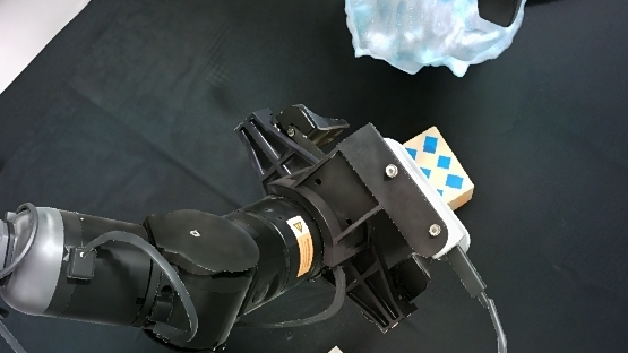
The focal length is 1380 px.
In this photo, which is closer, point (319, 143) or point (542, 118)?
point (319, 143)

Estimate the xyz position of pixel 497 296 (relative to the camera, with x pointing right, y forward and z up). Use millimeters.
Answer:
(142, 1066, -93)

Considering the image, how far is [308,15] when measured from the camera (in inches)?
44.11

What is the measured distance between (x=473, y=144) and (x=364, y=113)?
90 mm

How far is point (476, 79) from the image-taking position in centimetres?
110.0

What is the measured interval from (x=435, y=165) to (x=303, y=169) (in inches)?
7.05

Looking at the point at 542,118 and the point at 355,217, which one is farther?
the point at 542,118

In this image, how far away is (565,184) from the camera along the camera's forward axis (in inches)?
42.49

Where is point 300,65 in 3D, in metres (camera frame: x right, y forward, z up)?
(-0.011, 1.113, 0.090)

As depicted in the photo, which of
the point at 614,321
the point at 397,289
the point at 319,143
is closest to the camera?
the point at 397,289

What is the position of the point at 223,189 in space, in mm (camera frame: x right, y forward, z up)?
(-72, 1097, -10)

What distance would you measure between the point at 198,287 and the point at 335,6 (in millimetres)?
437

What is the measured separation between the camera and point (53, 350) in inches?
42.56

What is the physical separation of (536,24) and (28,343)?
476 mm

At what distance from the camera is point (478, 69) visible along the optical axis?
1.102m

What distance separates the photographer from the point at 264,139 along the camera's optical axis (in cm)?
90.2

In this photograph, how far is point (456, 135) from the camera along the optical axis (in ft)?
3.585

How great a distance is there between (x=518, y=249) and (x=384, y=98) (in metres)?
0.160

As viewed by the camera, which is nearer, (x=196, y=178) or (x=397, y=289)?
(x=397, y=289)

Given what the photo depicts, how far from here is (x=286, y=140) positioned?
89.2cm

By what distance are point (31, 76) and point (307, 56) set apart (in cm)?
22.6

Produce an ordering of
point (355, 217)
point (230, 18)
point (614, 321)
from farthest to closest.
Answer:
point (230, 18) > point (614, 321) > point (355, 217)

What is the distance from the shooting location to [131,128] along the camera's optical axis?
1.112 meters
